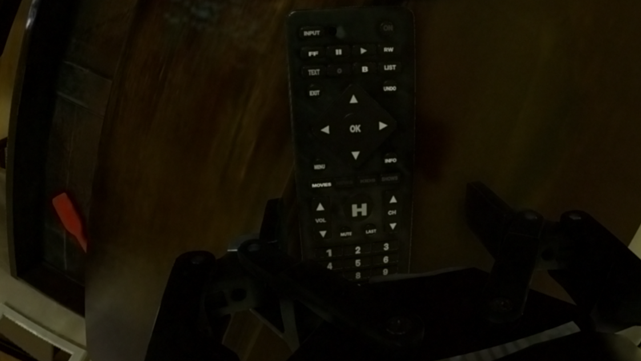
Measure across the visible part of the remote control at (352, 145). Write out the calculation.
Physical span: about 5.3 cm
Endpoints: (292, 148), (414, 143)
Span in the image = sqrt((414 - 292)^2 + (148 - 143)^2) = 122 px
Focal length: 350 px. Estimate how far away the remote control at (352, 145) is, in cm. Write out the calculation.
Distance = focal length * physical span / span in the image = 350 * 5.3 / 122 = 15.2 cm
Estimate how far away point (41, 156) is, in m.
0.526
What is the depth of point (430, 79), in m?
0.169
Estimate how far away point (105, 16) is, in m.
0.475
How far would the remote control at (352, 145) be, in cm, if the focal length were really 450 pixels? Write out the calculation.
Distance = focal length * physical span / span in the image = 450 * 5.3 / 122 = 19.5 cm
